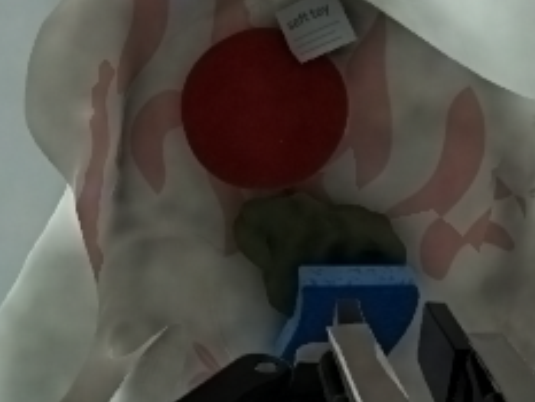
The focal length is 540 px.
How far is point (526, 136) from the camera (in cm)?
26.0
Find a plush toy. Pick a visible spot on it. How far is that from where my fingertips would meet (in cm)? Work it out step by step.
Where the fingertips would meet: at (387, 329), depth ≈ 16.8 cm
Plush toy: at (265, 118), depth ≈ 20.4 cm
Forward = object depth - fingertip depth = 20.4 - 16.8 = 3.6 cm
Right of the fingertips ≈ -4.0 cm
Down from the fingertips ≈ -7.4 cm
Distance = √(forward² + right² + down²) = √(3.6² + (-4.0)² + (-7.4)²) = 9.1 cm
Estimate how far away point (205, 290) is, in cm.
31.0
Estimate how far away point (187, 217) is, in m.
0.29
